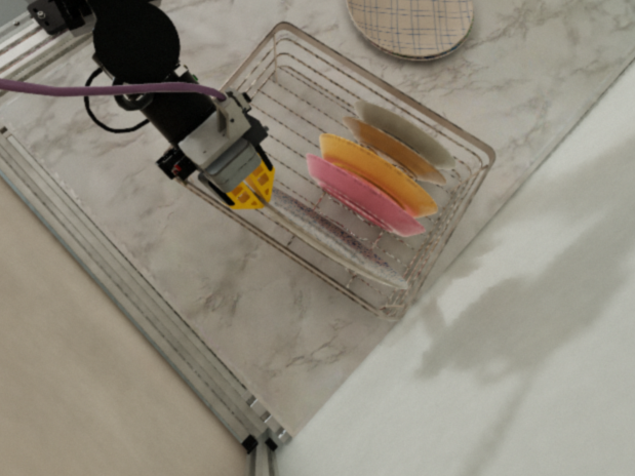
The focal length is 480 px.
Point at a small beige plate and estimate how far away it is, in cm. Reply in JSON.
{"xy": [379, 140], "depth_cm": 64.8}
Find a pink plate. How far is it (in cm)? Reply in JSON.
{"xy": [348, 184], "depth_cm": 58.9}
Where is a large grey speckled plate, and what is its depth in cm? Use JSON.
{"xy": [365, 261], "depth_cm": 61.1}
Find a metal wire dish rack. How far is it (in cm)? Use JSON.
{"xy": [471, 140], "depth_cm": 71.8}
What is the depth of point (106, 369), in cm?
40.8
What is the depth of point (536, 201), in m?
0.61
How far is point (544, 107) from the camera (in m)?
0.88
